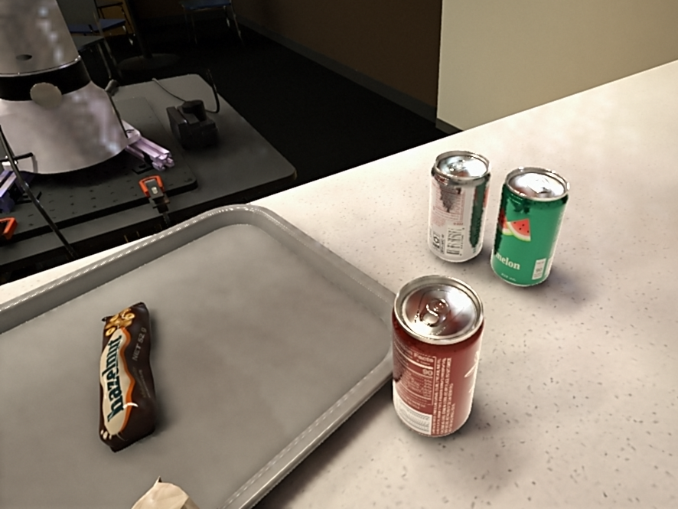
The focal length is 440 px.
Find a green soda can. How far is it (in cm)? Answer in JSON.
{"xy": [534, 190], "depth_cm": 37.4}
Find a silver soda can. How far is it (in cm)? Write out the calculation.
Position in the image: (457, 236)
Endpoints: (455, 261), (462, 150)
Span in pixels = √((462 − 455)² + (261 − 150)²) = 111 px
True span ≈ 11.3 cm
Depth = focal length × true span ÷ span in pixels = 440 × 11.3 ÷ 111 = 44.8 cm
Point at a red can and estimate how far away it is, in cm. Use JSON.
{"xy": [453, 312], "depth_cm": 26.5}
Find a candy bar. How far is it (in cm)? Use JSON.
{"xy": [118, 379], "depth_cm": 31.5}
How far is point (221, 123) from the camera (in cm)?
88.6
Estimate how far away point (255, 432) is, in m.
0.31
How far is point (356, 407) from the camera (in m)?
0.31
